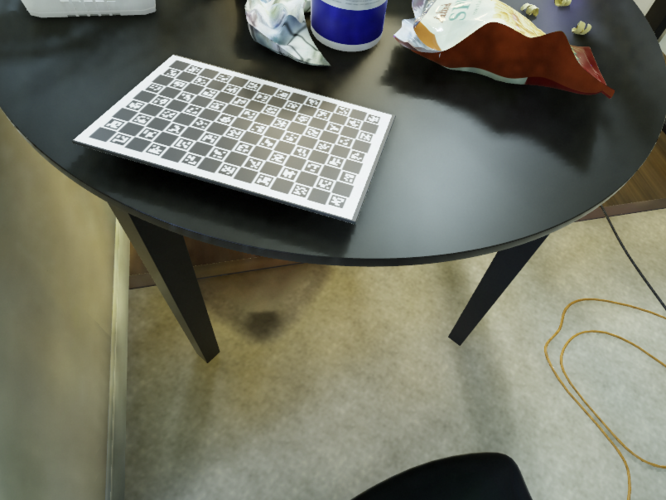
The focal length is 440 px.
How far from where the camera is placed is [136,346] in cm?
117.0

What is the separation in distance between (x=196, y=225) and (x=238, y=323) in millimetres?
787

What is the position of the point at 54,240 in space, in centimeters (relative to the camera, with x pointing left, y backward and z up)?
(52.1, -88.0, 1.6)

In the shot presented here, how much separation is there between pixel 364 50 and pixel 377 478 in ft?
2.979

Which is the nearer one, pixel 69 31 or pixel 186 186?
pixel 186 186

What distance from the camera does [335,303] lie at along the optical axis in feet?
4.150

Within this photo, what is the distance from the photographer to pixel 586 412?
1124mm

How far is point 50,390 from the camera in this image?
77.1cm

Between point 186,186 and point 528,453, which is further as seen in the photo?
point 528,453

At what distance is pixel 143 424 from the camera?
1.070 m

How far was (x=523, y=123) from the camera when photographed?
0.590 metres

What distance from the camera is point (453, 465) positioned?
2.019 feet

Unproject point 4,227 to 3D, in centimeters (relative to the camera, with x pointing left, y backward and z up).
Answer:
(49.6, -71.8, 3.3)

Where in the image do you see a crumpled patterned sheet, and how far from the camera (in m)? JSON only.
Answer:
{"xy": [274, 29], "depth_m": 0.639}

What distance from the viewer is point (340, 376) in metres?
1.152

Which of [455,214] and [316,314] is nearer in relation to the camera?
[455,214]

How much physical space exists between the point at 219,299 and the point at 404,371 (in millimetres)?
543

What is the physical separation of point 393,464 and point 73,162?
915mm
